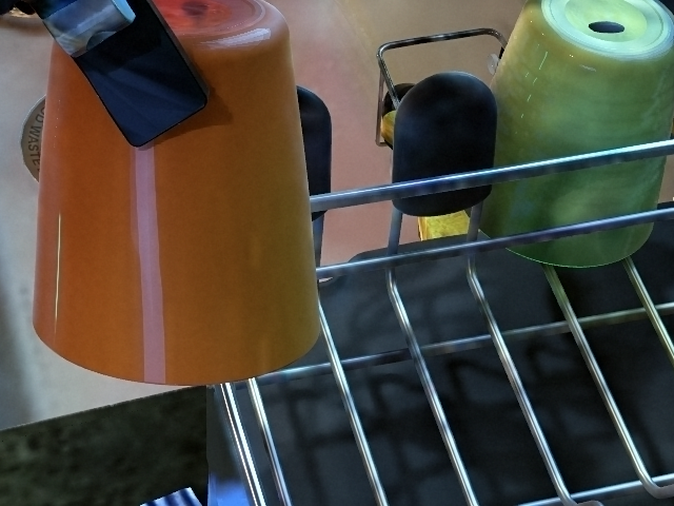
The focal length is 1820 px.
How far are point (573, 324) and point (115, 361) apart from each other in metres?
0.265

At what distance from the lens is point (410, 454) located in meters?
0.653

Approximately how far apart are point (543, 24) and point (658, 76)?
0.043 m

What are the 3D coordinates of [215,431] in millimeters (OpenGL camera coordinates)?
(-39, -57, -579)

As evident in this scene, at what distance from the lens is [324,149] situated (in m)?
0.618

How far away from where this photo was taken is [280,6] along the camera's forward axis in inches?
46.75

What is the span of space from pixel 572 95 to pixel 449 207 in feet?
0.202

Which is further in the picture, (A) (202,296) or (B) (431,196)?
(B) (431,196)

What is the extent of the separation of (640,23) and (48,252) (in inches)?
10.73

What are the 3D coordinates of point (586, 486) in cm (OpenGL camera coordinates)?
(8.9, -8.3, -64.7)

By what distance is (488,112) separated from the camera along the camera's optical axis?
628 mm

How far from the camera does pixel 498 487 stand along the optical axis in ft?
2.116

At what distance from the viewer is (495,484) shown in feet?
2.119

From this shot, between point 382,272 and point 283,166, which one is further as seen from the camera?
point 382,272

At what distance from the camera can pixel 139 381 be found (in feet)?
1.436

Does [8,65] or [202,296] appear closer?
[202,296]

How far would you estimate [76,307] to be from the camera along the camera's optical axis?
44.0 cm
